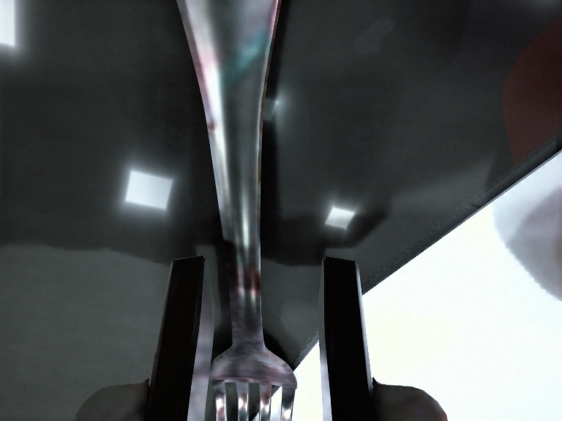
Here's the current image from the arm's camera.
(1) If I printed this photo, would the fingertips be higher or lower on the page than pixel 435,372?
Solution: Higher.
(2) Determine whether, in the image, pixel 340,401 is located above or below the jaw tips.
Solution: Below.
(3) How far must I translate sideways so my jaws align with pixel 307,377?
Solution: Right 1.1 centimeters.
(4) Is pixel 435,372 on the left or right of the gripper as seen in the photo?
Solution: Right.
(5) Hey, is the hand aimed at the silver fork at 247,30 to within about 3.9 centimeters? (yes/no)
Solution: No.
